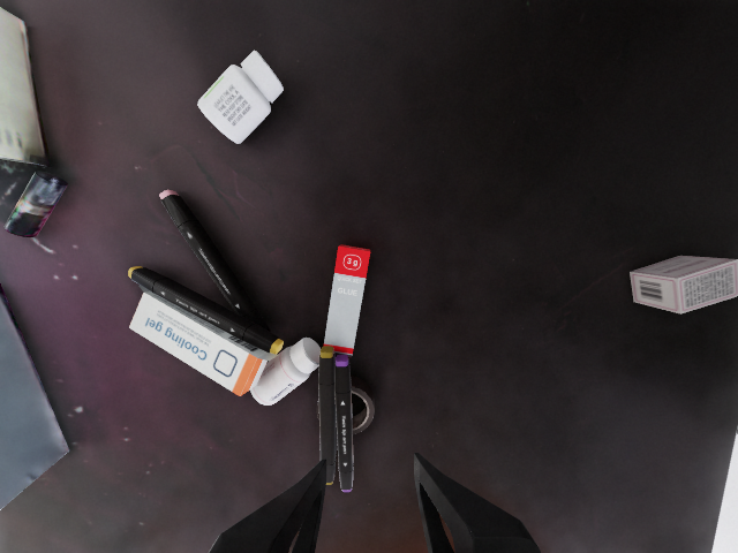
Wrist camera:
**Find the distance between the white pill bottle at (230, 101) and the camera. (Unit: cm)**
approx. 15.6 cm

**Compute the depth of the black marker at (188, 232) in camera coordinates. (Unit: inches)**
approx. 7.4 in

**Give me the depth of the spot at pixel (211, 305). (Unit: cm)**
approx. 19.3 cm

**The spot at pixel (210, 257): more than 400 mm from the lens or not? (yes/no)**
no

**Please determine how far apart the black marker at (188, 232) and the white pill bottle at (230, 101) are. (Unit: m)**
approx. 0.105 m

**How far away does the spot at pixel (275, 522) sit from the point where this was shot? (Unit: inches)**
approx. 3.0 in

